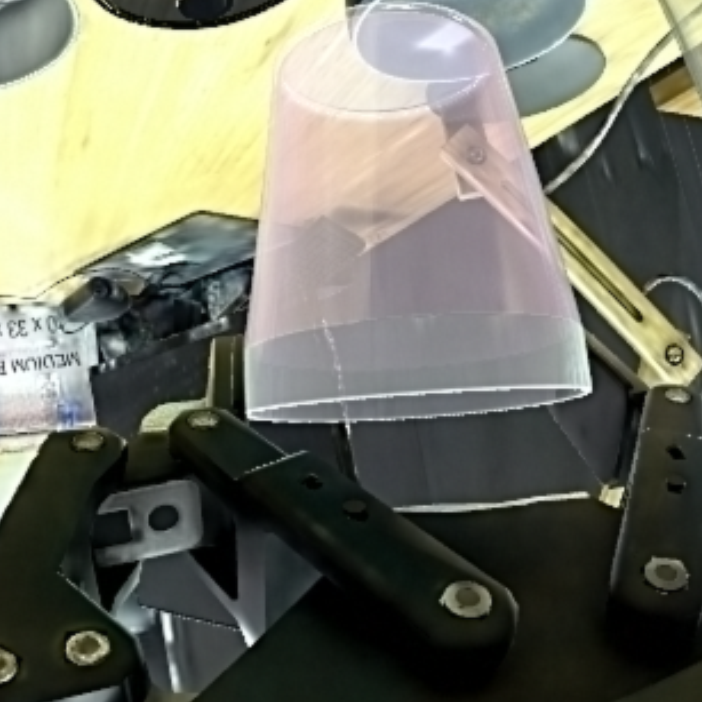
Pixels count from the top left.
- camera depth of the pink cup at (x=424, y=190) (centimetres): 12.7
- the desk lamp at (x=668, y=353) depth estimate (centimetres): 45.7
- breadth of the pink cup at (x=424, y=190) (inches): 2.3
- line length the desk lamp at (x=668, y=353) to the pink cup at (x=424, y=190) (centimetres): 42.4
